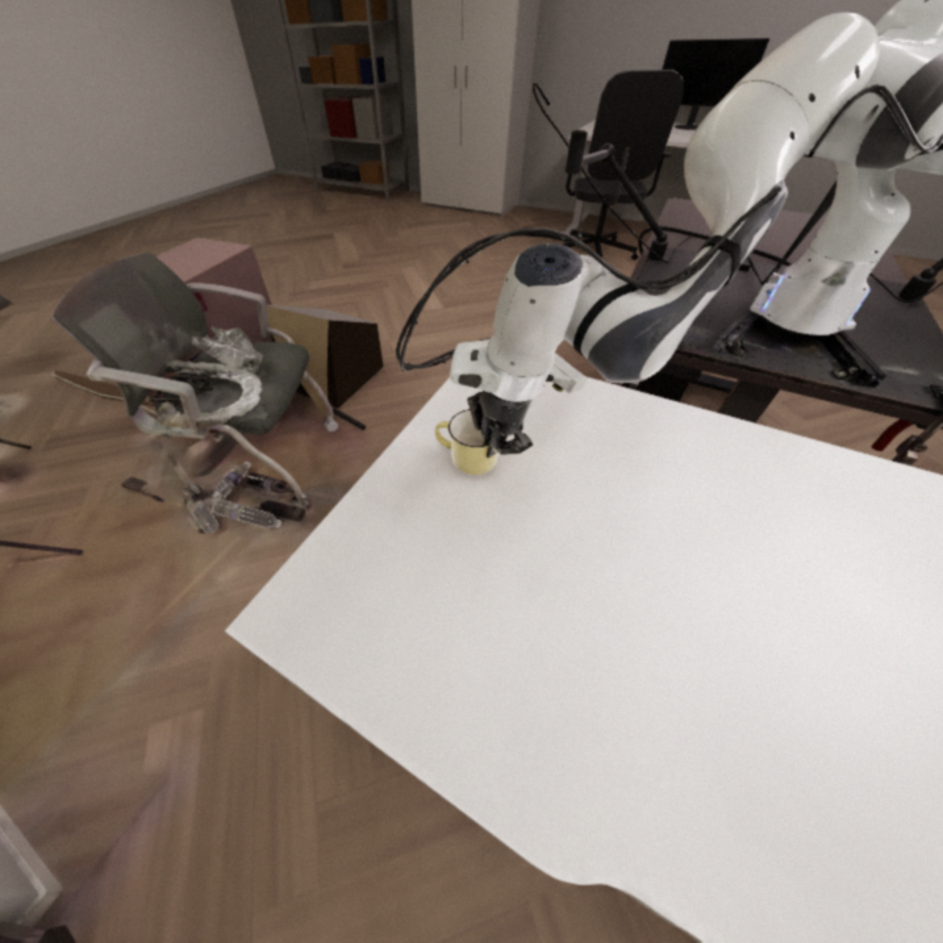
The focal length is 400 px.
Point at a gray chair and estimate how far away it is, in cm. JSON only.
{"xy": [109, 301], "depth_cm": 124.7}
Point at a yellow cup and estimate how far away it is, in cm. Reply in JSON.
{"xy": [459, 430], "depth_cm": 75.8}
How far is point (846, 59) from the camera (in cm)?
39.9
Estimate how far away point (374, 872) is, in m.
0.89
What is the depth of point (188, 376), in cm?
143.3
